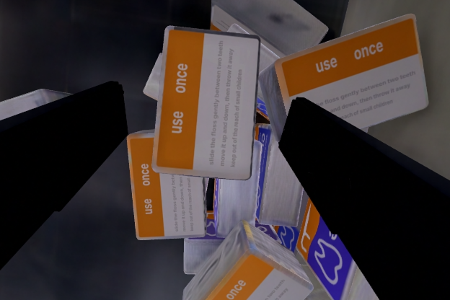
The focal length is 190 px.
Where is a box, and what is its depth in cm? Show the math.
Pixel: (197, 102)
Endpoints: (201, 177), (214, 30)
Size in the image = √((214 - 201)² + (177 - 30)²) = 148 px
Real size ≈ 8.5 cm
Distance from the camera = focal length · real size / size in the image = 190 · 8.5 / 148 = 10.9 cm
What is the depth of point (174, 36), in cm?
11.1
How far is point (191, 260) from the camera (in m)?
0.168
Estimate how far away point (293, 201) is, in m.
0.160
